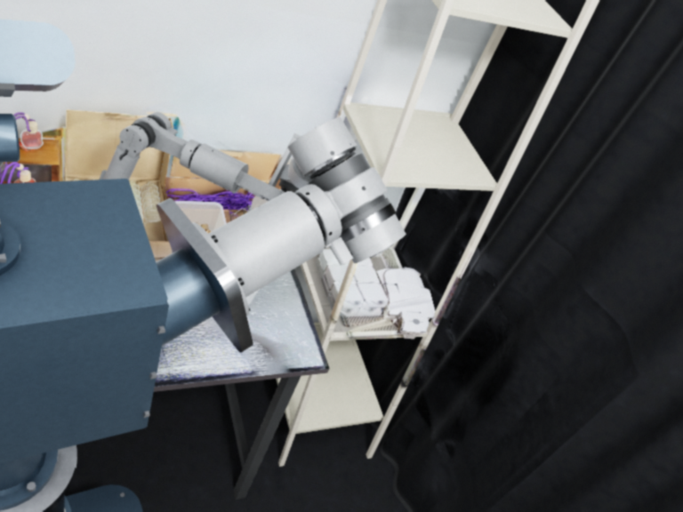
How far are the spot at pixel [654, 404] and the cream rack at [439, 156] from each other? Use meters. No need to be exact. Answer: 0.7 metres
How far are the spot at pixel [442, 223] and the spot at pixel [25, 88] from each other? Use meters. No need to be exact. Answer: 1.4 metres
How far are the spot at pixel [344, 180] and the spot at pixel [394, 347] from each other? Use meters. No need to be exact. Answer: 1.3 metres
How far are the spot at pixel [514, 500] and the spot at pixel [627, 261] from each other? Use meters. No need to be exact. Answer: 0.7 metres
Okay, the cream rack at [439, 156] versus the spot at pixel [627, 261]: which one's closer to the camera? Answer: The spot at pixel [627, 261]
Tell me the distance from the viewpoint to the spot at pixel [442, 223]. Use meters. No need to be exact. Answer: 1.8 metres
